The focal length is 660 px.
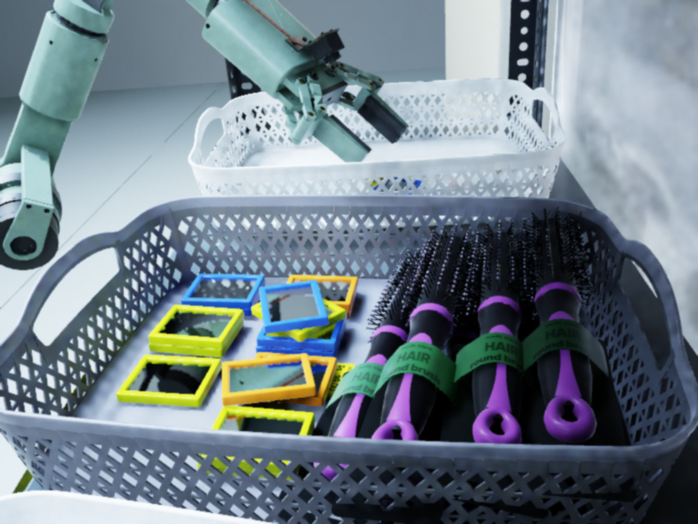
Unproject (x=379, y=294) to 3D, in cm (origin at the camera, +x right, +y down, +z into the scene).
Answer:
(2.3, 2.4, 50.0)

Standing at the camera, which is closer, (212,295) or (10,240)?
(212,295)

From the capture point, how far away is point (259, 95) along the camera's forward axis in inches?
30.94

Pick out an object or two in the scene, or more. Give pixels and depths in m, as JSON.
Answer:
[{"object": "small blue mirror", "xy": [274, 339], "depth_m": 0.428}, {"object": "small orange mirror", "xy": [236, 377], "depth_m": 0.390}, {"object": "grey basket", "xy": [149, 442], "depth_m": 0.283}, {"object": "hair brush", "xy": [490, 418], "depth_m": 0.301}, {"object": "white basket", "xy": [463, 167], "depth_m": 0.554}, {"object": "small yellow mirror", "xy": [192, 379], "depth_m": 0.408}]

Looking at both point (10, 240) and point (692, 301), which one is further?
point (10, 240)

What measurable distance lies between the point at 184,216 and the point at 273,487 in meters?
0.278

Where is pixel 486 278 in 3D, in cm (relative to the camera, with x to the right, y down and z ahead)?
(8.4, 1.0, 40.3)

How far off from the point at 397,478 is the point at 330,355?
157 mm

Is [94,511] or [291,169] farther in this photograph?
[291,169]

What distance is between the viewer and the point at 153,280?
1.621 feet

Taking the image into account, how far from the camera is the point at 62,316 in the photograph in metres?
2.289

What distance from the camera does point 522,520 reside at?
284 millimetres

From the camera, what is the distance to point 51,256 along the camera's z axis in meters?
0.686

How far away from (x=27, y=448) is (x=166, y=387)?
0.350ft

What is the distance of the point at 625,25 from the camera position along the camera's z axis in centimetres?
58.1

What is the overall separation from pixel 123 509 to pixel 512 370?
18.8 cm

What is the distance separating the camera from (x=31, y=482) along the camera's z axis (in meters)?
0.344

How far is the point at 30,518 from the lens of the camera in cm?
24.9
